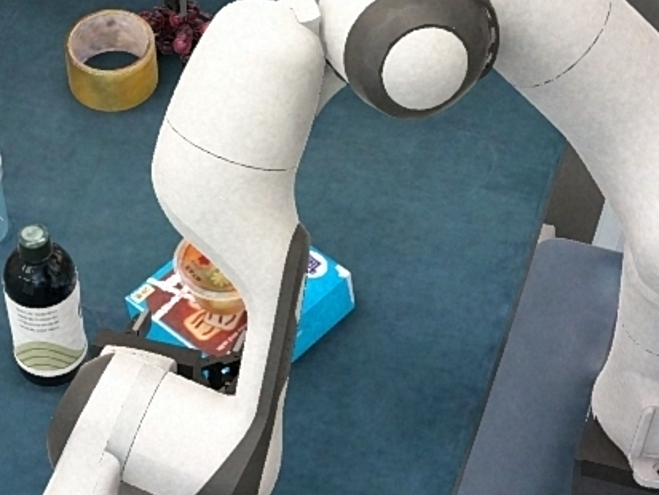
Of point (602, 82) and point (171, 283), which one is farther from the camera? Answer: Point (171, 283).
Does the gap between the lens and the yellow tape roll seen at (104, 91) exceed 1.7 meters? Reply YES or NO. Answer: YES.
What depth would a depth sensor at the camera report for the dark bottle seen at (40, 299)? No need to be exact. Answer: Approx. 2.6 meters.
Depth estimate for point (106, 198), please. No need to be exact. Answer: Approx. 2.8 meters.
